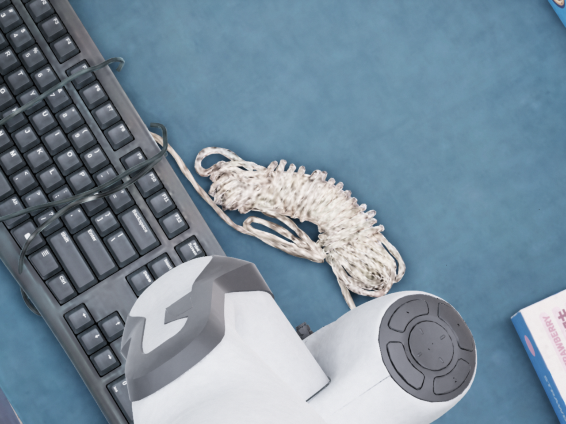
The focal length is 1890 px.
**Is the separation between the beige rope hank located at column 355, row 241 and the camera under 0.6 m? Format: JSON**
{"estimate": false}

**In this picture, how far from the camera is pixel column 61, row 158? (Unit: meters) Format: JSON**
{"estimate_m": 1.48}

**Estimate how far the beige rope hank located at column 355, row 241 lies from pixel column 185, row 162 in the physical scene. (Unit: meters) Format: JSON**
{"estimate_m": 0.15}

**what is distance of pixel column 457, row 133 to the camera
(Unit: meters) Format: JSON**
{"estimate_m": 1.53}

